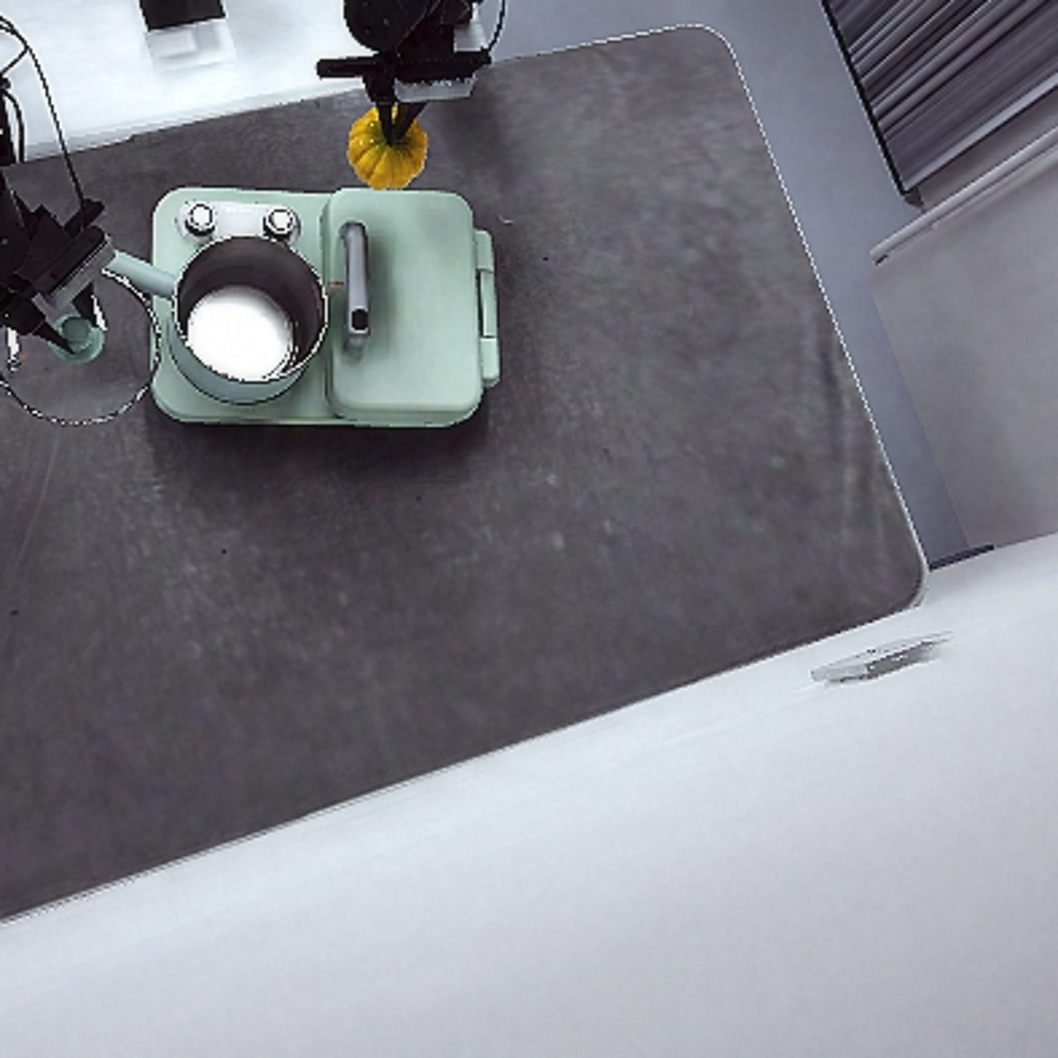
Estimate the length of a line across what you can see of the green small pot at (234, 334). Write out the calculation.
True size ≈ 16.3 cm
Opposite edges: (169, 343), (297, 250)
Size in the image = √((297 - 169)² + (343 - 250)²) = 158 px
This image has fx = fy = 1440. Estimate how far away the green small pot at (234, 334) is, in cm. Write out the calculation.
Depth = focal length · true size / size in the image = 1440 · 16.3 / 158 = 148.6 cm
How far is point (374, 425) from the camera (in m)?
1.569
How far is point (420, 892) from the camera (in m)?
0.755
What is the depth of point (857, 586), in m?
1.685
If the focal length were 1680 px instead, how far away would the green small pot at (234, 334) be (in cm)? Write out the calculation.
Depth = focal length · true size / size in the image = 1680 · 16.3 / 158 = 173.3 cm
